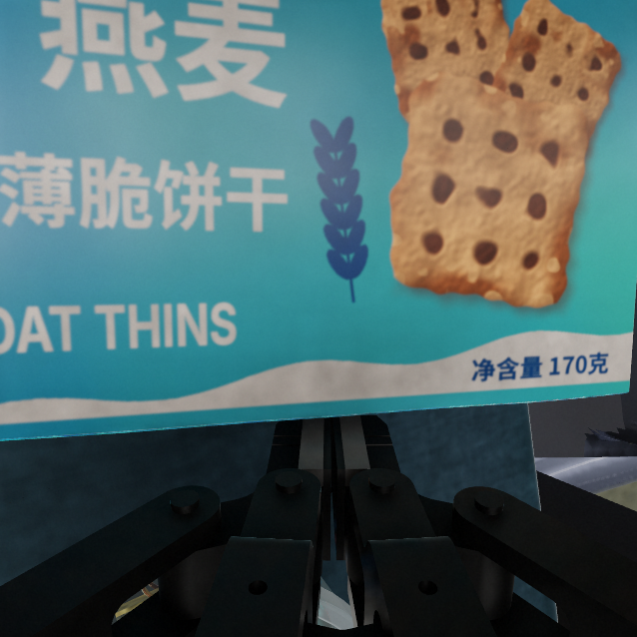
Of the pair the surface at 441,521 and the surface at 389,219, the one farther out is the surface at 389,219.
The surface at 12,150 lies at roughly 98 millimetres from the camera.
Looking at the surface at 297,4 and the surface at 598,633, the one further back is the surface at 297,4.
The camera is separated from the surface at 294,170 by 113 millimetres.
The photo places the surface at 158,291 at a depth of 108 millimetres.
